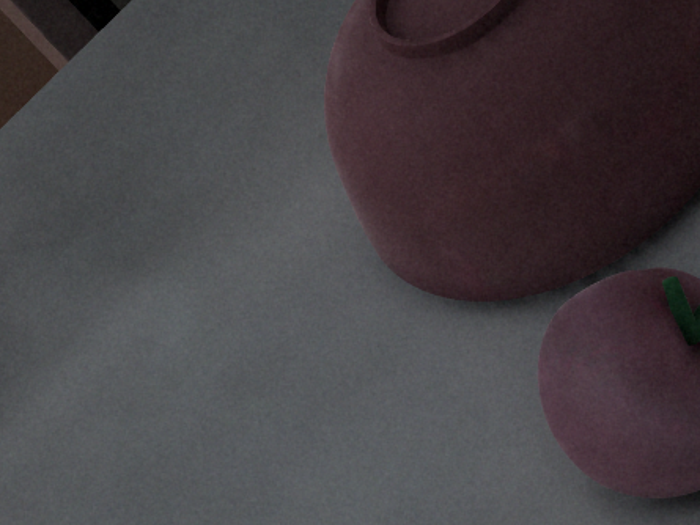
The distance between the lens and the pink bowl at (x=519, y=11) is 48.0 cm.
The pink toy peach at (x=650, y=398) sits 40.5 cm from the camera.
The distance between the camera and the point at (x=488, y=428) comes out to 48.2 cm.
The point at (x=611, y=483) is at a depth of 42.5 cm.
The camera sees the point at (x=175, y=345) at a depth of 58.5 cm.
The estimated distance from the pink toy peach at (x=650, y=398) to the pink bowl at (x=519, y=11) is 13.8 cm.
